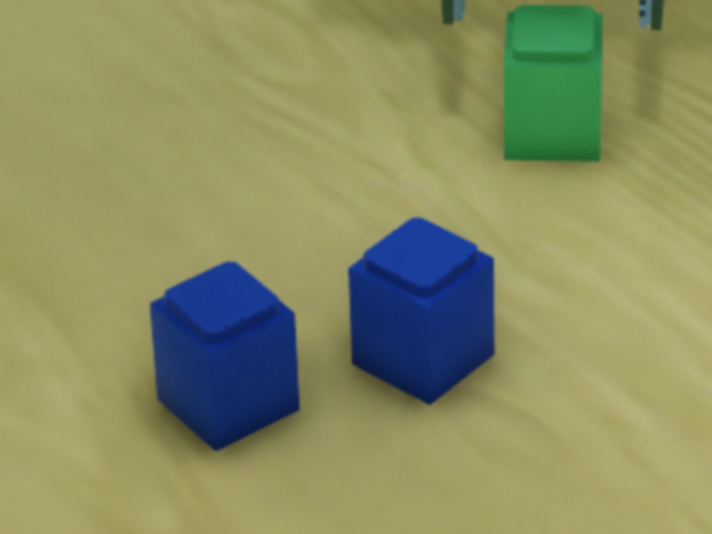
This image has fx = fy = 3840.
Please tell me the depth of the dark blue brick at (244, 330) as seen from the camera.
about 1.16 meters

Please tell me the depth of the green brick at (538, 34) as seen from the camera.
about 1.27 meters

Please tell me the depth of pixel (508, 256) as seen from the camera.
about 1.25 meters

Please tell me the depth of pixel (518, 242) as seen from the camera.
about 1.25 meters

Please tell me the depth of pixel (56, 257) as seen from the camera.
about 1.25 meters

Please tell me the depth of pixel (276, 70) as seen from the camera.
about 1.33 meters

